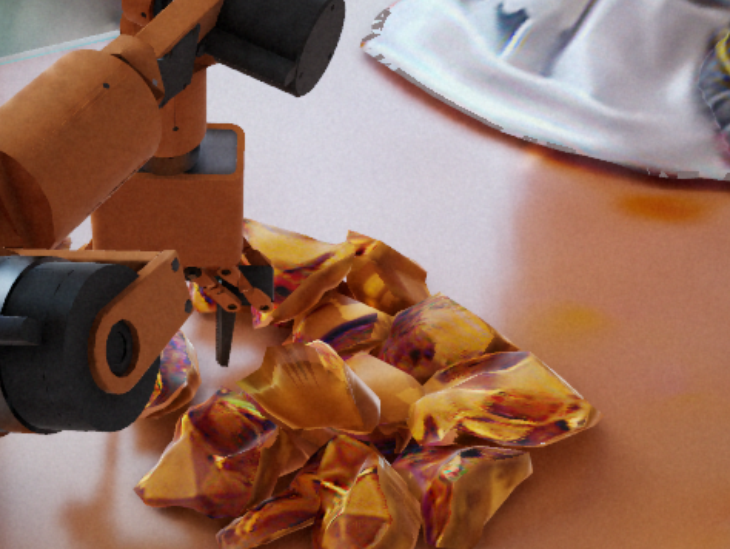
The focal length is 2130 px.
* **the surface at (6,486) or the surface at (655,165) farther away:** the surface at (655,165)
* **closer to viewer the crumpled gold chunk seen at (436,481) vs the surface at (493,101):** the crumpled gold chunk seen at (436,481)
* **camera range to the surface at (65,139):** 0.9 m
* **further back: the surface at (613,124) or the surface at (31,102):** the surface at (613,124)
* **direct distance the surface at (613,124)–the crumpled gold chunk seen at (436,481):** 0.5 m
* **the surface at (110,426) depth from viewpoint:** 0.7 m
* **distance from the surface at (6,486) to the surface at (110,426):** 0.5 m
